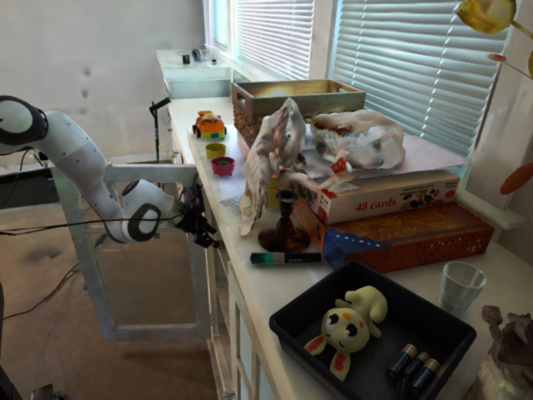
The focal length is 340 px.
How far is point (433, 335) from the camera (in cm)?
41.5
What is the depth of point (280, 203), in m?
0.573
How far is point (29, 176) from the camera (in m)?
1.131
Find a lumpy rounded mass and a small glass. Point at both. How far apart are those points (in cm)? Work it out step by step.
Lumpy rounded mass: at (361, 140), depth ≈ 54.3 cm
Small glass: at (456, 280), depth ≈ 47.7 cm
Gap across the image ≈ 23.7 cm
Depth gap = 54.3 - 47.7 = 6.6 cm
Straight-line distance = √(gap across the image² + depth gap²) = √(23.7² + 6.6²) = 24.6 cm
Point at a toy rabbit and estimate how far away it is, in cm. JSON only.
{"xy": [339, 327], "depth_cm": 39.2}
